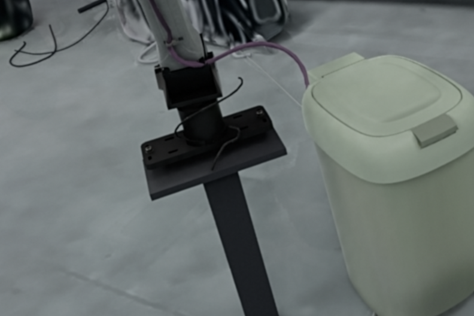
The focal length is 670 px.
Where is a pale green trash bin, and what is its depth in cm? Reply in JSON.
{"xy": [390, 142], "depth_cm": 94.0}
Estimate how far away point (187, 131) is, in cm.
99.3
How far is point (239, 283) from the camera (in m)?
1.110
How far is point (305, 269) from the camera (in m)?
1.322
